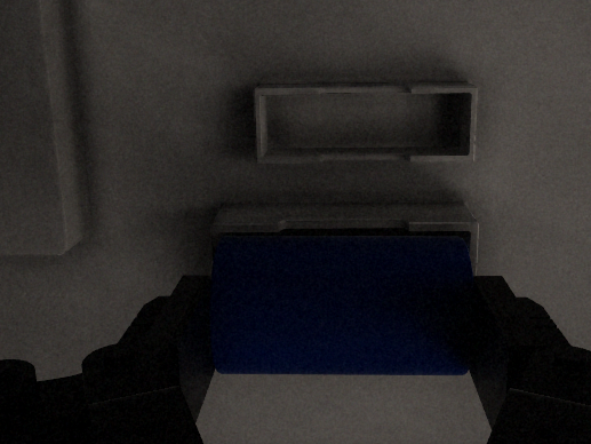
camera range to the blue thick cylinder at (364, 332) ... 14.6 cm
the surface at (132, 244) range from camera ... 19.0 cm
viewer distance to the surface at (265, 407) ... 20.2 cm
